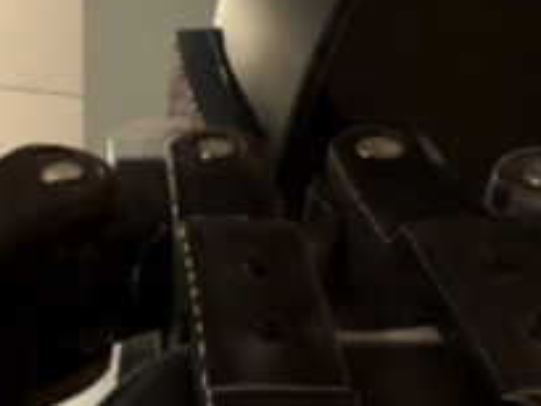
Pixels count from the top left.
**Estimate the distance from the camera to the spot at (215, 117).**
132mm

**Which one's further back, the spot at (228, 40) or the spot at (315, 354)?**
the spot at (228, 40)

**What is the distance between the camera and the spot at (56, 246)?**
103mm

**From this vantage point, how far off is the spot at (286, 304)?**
89mm

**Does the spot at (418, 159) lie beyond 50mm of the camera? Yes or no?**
yes

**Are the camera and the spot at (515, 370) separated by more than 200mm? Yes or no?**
no

